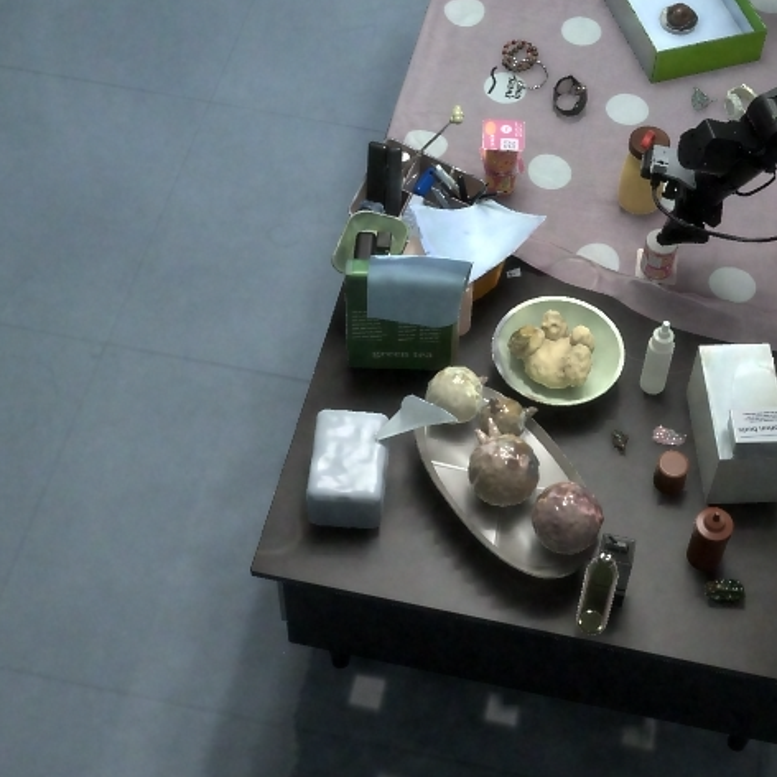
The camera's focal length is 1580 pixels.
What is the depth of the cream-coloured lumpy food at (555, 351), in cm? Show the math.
Physical span ~ 12.2 cm
Opposite edges: (516, 330), (590, 371)
Span in pixels = sqrt((590 - 516)**2 + (371 - 330)**2) = 85 px
Distance from the camera = focal length * physical span / span in pixels = 1580 * 12.2 / 85 = 226.8 cm
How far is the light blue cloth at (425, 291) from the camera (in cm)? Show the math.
Physical span ~ 12.8 cm
Opposite edges: (367, 288), (462, 293)
Span in pixels = sqrt((462 - 367)**2 + (293 - 288)**2) = 95 px
Distance from the camera = focal length * physical span / span in pixels = 1580 * 12.8 / 95 = 212.9 cm
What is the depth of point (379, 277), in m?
2.105
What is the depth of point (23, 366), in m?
2.772
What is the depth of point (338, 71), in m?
3.258
